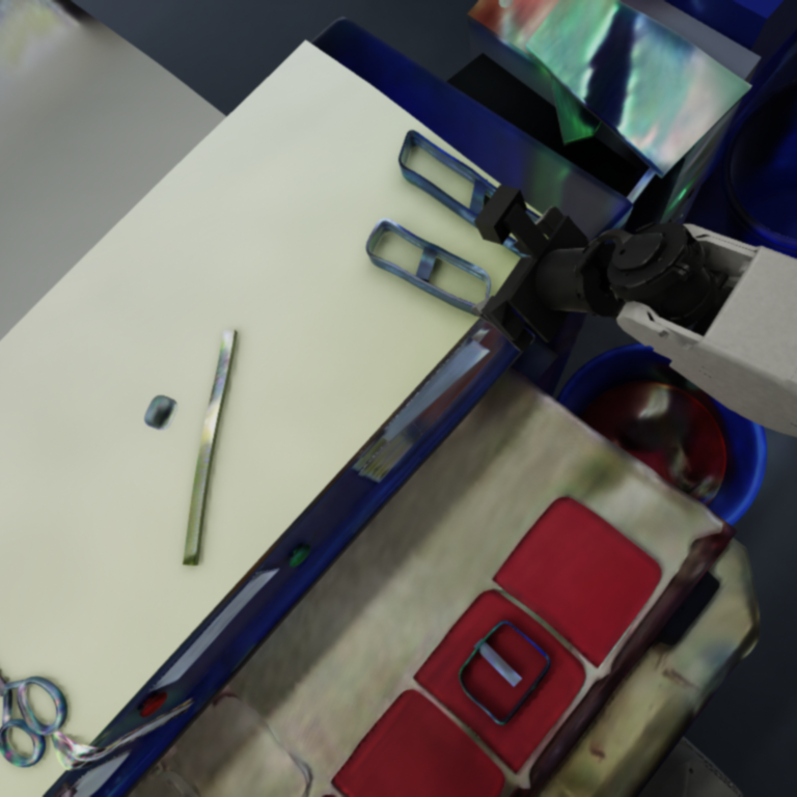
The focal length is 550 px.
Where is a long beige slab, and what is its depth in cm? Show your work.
Location: (722, 619)
Opposite edges: (615, 657), (698, 715)
Apparent size = √((698 - 615)² + (715 - 657)²) = 101 px
True size ≈ 16.0 cm
Depth = focal length · true size / apparent size = 550 · 16.0 / 101 = 87.1 cm
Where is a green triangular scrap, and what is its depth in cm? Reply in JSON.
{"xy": [570, 116], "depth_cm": 85.3}
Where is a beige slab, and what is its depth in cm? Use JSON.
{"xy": [511, 439], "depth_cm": 100.8}
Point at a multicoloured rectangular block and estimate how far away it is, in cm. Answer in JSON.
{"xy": [655, 116], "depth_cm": 81.9}
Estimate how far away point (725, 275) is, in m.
0.42
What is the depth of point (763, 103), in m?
1.58
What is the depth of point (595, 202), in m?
0.79
